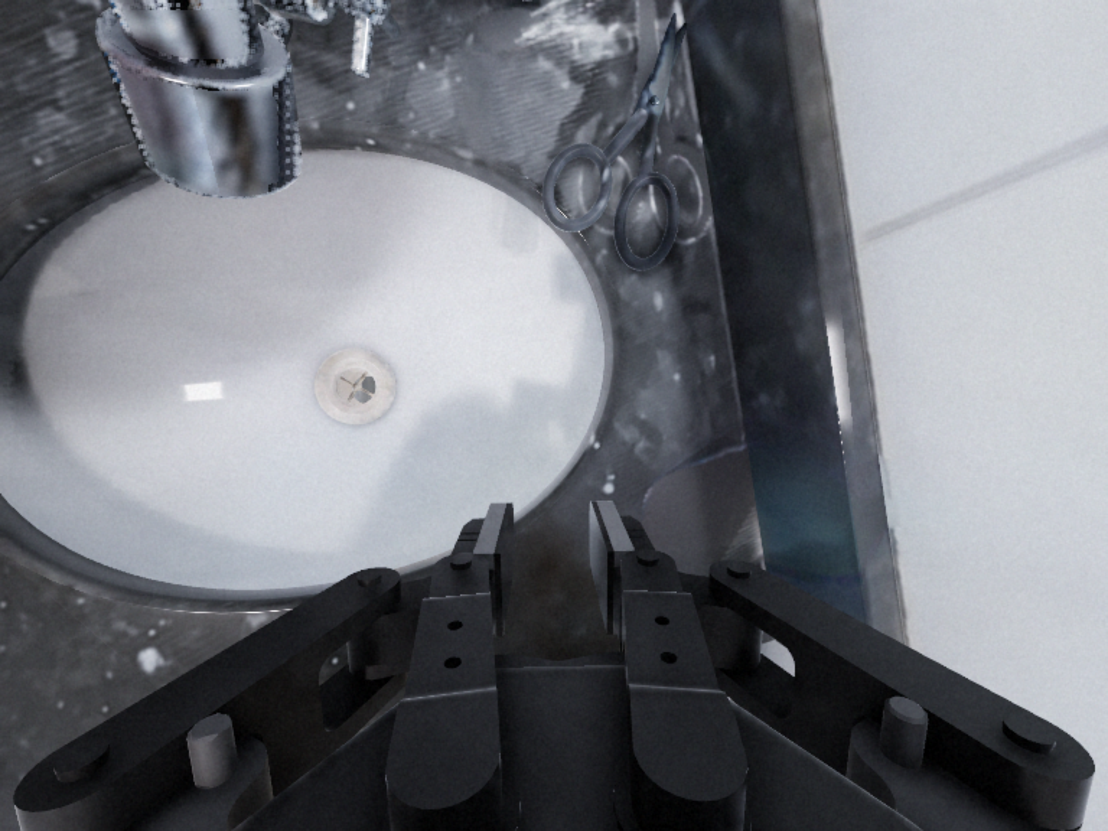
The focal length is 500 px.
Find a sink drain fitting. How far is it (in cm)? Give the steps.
Pixel: (328, 375)
Endpoints: (314, 385), (396, 385)
Span in the image = 396 - 314 = 82 px
Actual span ~ 5.8 cm
Depth = focal length * actual span / span in the image = 500 * 5.8 / 82 = 35.4 cm
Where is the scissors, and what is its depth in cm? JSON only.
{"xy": [641, 116], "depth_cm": 28.7}
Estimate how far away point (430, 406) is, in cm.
37.9
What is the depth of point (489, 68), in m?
0.272
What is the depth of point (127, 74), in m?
0.061
